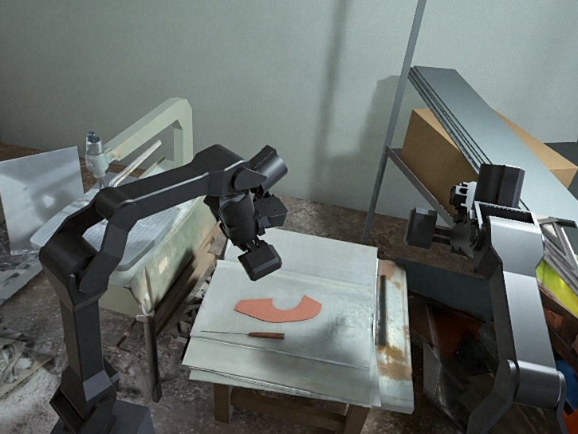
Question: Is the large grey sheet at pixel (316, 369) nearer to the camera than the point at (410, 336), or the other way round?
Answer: Pretty sure it's the large grey sheet at pixel (316, 369).

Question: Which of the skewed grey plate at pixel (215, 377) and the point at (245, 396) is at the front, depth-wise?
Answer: I'd say the skewed grey plate at pixel (215, 377).

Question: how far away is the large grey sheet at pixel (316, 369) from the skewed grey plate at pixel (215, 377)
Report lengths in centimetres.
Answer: Looks like 18.7 cm.

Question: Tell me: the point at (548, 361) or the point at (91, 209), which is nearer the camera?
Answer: The point at (548, 361) sits closer.

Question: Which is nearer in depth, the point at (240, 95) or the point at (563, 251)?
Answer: That's the point at (563, 251).

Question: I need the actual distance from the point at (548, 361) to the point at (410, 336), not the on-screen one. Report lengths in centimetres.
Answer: 102.0 cm

